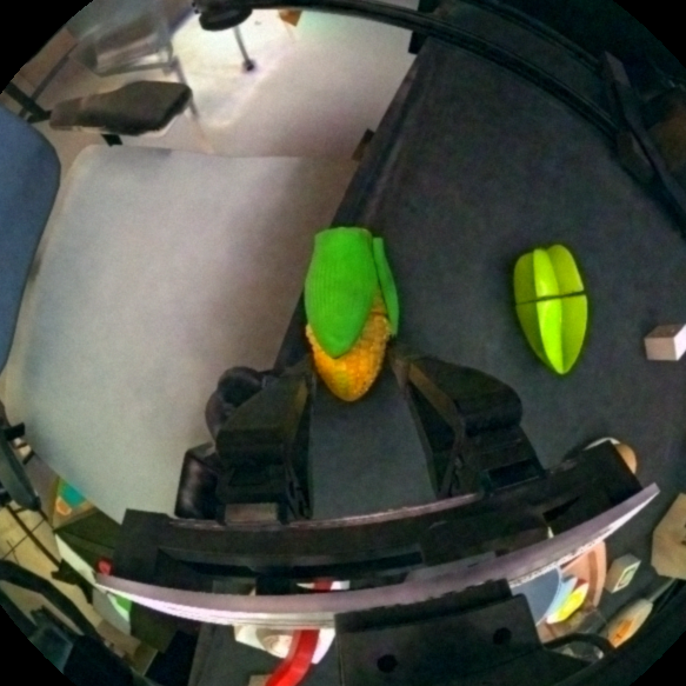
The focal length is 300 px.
Q1. What depth does the camera see the yellow corn at x=367, y=361 at? Say it as you would aloud.
A1. thirteen centimetres

Q2. what's the real distance the white small block at x=660, y=344 to the point at x=234, y=386
Say it as you would aloud.
A2. thirty-three centimetres

Q3. distance from the point at x=372, y=244 to the yellow corn at x=367, y=361? Say it as you would aloud.
A3. five centimetres

Q4. If you measured from the camera, would the point at x=366, y=592 or the white small block at x=660, y=344 be closer?
A4. the point at x=366, y=592

Q5. Under 6.2 centimetres from the camera, the point at x=302, y=659? (yes/no)
A5. no

Q6. Estimate how far from the lens the green toy at x=535, y=266 is. Say it as you would aloud.
A6. fourteen centimetres

Q7. Quick one: the point at x=372, y=244 or the point at x=501, y=221, which is farther out from the camera?
A7. the point at x=501, y=221

